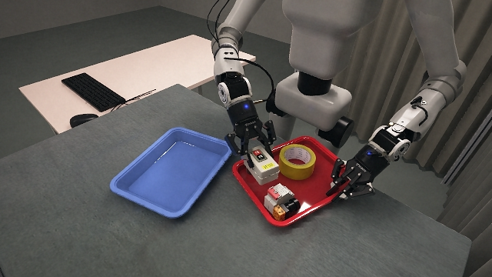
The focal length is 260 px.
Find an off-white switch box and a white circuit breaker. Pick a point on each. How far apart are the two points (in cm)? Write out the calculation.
Off-white switch box: at (264, 171), depth ≈ 66.3 cm
White circuit breaker: at (273, 195), depth ≈ 67.3 cm
Gap across the image ≈ 6.8 cm
Depth gap = 67.3 - 66.3 = 1.0 cm
Distance = √(gap across the image² + depth gap²) = √(6.8² + 1.0²) = 6.9 cm
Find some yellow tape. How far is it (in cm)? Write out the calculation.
Pixel: (305, 173)
Opposite edges: (279, 158), (314, 165)
Span in pixels = √((314 - 279)² + (165 - 158)²) = 36 px
Physical span ≈ 10.5 cm
Distance = focal length · physical span / span in pixels = 260 · 10.5 / 36 = 75.8 cm
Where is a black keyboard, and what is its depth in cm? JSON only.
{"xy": [81, 82], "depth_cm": 138.1}
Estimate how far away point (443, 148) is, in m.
1.748
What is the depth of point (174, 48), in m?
1.815
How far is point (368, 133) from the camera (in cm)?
203.2
